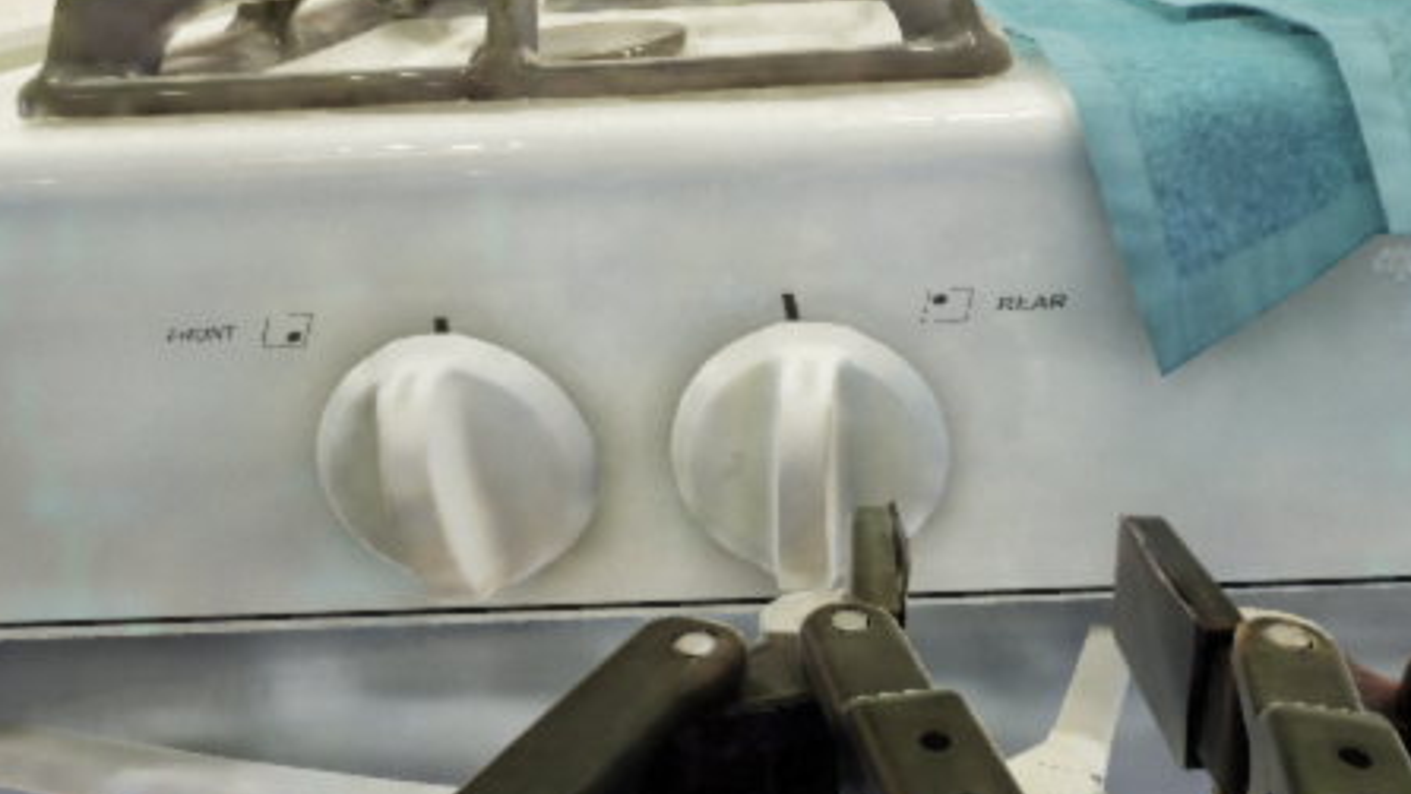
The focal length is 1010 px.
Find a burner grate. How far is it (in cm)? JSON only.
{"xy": [102, 23], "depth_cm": 26.5}
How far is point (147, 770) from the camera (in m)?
0.244
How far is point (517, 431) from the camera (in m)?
0.208
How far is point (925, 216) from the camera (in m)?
0.216
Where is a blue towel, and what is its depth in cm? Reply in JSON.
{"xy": [1232, 172], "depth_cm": 19.9}
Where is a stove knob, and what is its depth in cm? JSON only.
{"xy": [814, 444], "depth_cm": 19.2}
